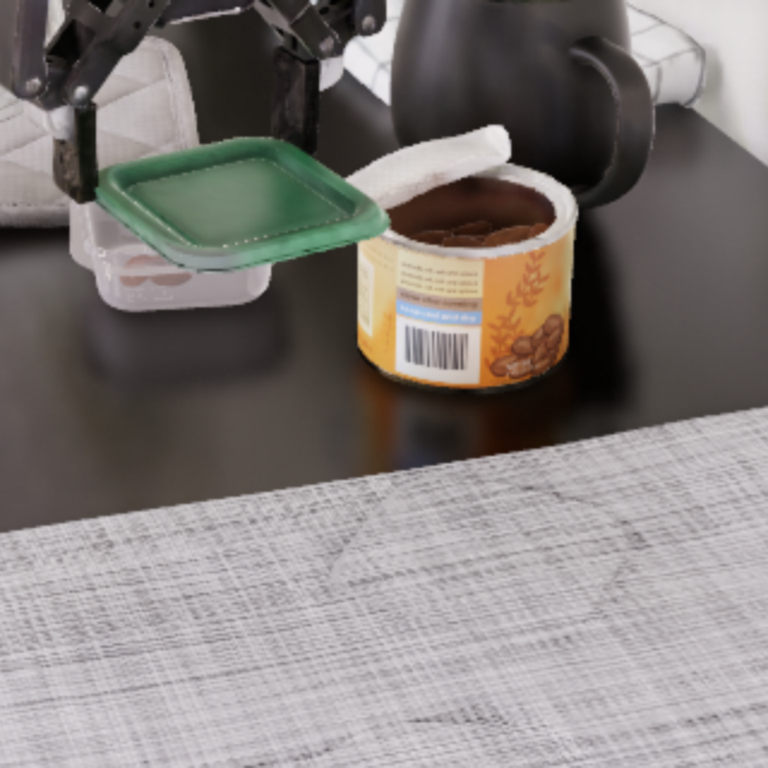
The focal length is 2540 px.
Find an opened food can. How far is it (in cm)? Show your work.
Location: (512, 344)
Edges: (458, 136), (473, 393)
Apparent span = √((473 − 458)² + (393 − 136)²) = 257 px
Actual span ≈ 10.7 cm
Distance from the camera = focal length × actual span ÷ apparent span = 2540 × 10.7 ÷ 257 = 105.8 cm
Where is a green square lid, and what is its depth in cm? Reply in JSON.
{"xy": [248, 193], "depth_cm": 90.2}
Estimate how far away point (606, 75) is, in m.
1.045
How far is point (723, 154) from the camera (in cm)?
117.9
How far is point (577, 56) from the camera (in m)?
1.057
